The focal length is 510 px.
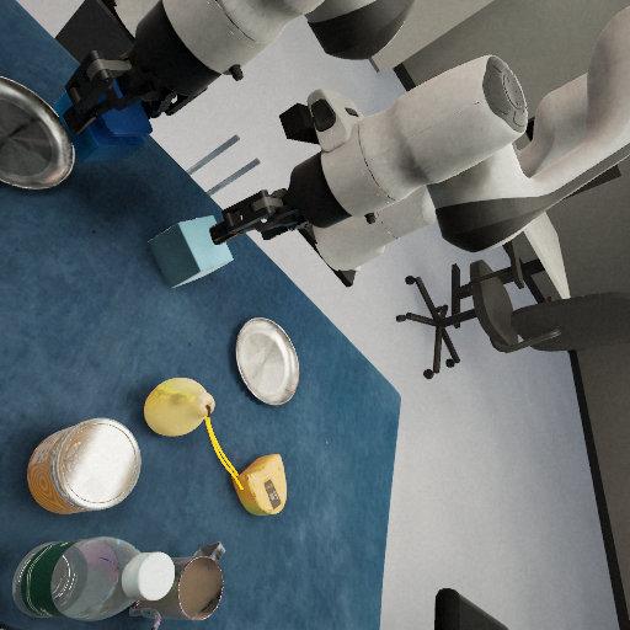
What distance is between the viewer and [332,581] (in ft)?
2.479

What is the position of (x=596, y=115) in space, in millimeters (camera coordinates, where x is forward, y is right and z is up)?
(556, 308, 219)

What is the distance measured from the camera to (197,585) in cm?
53.7

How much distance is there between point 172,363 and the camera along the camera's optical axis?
64.9 centimetres

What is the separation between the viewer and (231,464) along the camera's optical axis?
26.52 inches

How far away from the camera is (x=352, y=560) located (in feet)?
2.641

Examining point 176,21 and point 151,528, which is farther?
point 151,528

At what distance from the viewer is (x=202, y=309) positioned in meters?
0.718

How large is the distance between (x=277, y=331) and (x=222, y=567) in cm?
35.2

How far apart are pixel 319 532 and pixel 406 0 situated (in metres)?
0.689

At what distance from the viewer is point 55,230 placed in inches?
22.75

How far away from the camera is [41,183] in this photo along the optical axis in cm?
57.6

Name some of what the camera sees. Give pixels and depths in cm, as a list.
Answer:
- silver plate (275, 370): 79.6 cm
- clear bottle (55, 583): 39.3 cm
- yellow pear (167, 414): 56.1 cm

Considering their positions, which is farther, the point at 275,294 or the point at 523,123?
the point at 275,294

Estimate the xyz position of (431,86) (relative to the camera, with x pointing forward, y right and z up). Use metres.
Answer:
(0.436, 0.100, 0.197)

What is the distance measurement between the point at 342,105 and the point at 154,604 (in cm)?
52.7

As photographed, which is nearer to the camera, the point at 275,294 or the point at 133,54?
the point at 133,54

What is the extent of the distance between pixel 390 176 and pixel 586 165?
221 millimetres
